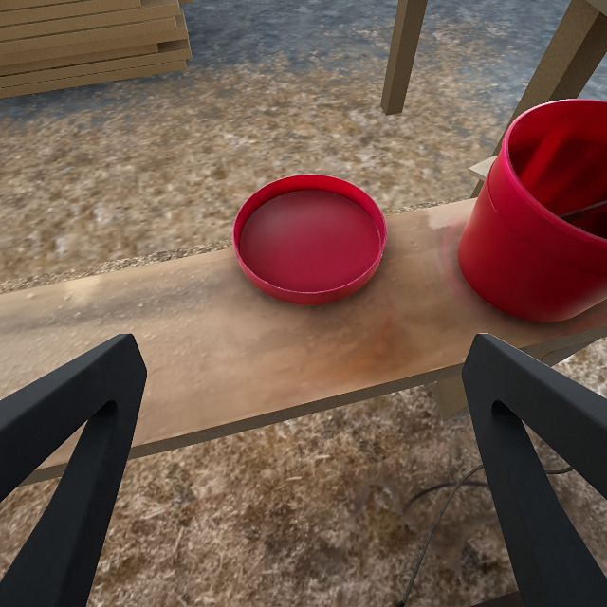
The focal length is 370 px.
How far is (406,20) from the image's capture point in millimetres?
1196

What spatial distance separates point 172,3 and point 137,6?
13.5 centimetres

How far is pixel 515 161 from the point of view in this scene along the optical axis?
258 mm

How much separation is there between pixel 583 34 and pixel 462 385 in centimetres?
65.8

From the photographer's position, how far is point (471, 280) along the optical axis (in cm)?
26.6

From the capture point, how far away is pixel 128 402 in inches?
3.21

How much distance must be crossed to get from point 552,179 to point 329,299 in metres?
0.189

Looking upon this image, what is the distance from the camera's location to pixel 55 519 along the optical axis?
0.221 feet

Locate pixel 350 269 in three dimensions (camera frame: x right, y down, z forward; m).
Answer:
(0.036, -0.026, 0.282)

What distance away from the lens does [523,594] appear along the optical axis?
0.224ft

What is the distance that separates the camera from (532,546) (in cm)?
6.5

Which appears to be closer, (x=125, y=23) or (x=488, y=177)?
(x=488, y=177)

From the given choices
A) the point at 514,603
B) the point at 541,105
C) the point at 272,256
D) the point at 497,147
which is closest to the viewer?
the point at 541,105

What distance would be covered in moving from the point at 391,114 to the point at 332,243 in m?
1.430

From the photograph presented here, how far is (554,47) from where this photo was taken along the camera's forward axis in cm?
68.9

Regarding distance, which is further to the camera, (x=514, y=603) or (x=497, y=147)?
(x=497, y=147)

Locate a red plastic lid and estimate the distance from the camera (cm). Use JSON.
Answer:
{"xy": [315, 238], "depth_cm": 29.7}

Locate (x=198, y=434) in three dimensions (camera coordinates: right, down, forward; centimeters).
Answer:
(-6.9, 8.6, 24.0)
